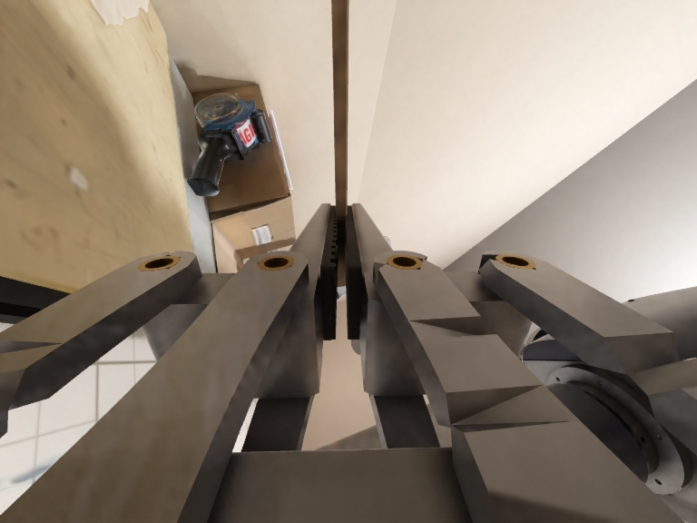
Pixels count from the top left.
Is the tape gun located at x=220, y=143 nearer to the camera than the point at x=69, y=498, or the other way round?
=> The point at x=69, y=498
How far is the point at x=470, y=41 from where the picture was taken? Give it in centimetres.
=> 70.9 centimetres
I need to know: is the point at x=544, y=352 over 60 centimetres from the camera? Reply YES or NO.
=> NO
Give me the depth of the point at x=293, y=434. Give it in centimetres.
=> 4.3 centimetres
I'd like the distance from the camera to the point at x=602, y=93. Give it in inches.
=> 43.8 inches
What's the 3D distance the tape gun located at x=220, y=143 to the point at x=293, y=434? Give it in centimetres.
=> 53.6 centimetres
